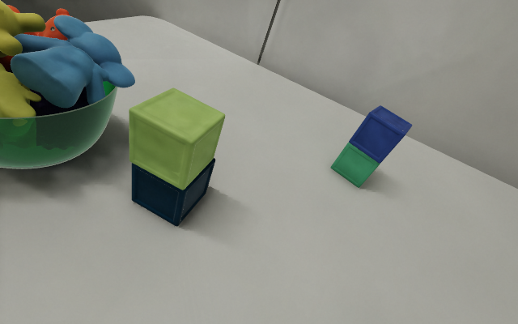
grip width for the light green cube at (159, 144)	81 millimetres
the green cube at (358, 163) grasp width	54 millimetres
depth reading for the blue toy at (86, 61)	207 millimetres
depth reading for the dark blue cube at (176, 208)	224 millimetres
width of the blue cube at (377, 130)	53 millimetres
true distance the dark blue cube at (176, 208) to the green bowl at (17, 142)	126 millimetres
